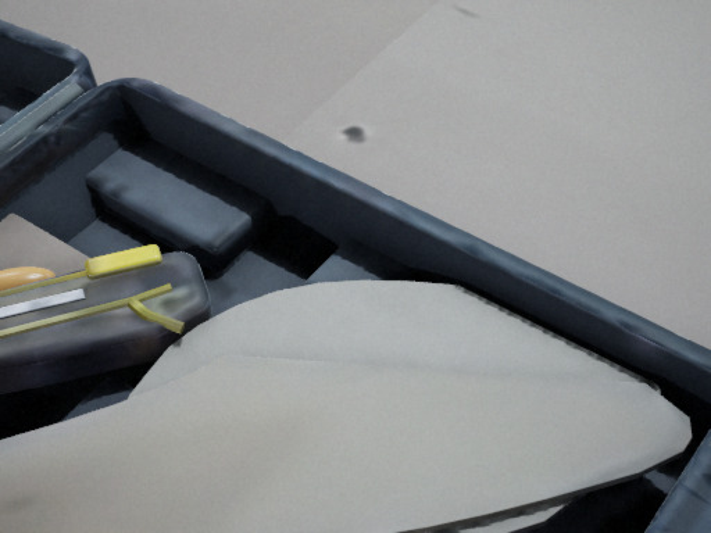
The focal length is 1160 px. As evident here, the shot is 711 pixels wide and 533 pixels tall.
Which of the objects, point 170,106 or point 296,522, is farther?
point 170,106

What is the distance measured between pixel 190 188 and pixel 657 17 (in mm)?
242

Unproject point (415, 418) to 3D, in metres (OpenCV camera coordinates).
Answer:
(0.018, 0.047, 0.355)

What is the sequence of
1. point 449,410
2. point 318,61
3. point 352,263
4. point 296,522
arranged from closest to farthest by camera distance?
1. point 296,522
2. point 449,410
3. point 352,263
4. point 318,61

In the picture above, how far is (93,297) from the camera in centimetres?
38.8

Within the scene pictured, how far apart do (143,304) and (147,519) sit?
7.9 cm

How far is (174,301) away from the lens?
0.39 meters

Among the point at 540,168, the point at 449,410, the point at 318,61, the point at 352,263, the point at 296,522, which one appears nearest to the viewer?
the point at 296,522

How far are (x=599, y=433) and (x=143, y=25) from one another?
358 millimetres

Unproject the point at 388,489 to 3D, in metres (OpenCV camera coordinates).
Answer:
(0.010, 0.065, 0.339)

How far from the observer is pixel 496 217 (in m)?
0.46

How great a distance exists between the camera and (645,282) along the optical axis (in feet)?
1.43

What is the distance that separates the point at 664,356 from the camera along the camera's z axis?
0.36m

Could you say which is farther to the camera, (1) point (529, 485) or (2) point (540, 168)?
(2) point (540, 168)

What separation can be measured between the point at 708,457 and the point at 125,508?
6.63 inches

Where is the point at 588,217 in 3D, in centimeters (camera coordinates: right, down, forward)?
(9.2, -1.9, 45.9)

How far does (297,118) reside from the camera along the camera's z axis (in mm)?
549

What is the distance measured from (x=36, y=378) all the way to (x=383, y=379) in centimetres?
11.3

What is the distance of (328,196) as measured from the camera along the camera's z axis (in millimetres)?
417

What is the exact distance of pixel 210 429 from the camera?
0.36 metres

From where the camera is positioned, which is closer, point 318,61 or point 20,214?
point 20,214

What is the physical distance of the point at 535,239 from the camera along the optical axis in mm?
452

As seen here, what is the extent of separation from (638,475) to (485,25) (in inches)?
10.58
